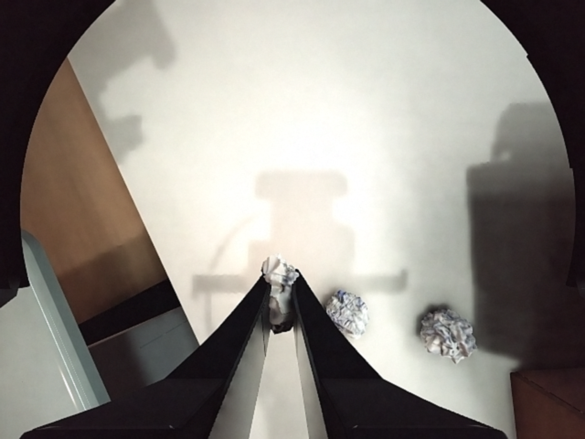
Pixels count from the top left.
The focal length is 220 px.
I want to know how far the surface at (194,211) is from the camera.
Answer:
8 in or so.
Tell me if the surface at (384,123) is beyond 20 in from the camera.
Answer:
No.
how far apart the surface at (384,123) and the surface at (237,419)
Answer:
About 9 in apart.
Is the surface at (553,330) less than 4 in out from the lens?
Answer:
No.
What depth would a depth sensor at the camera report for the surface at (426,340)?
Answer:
7 in from the camera.
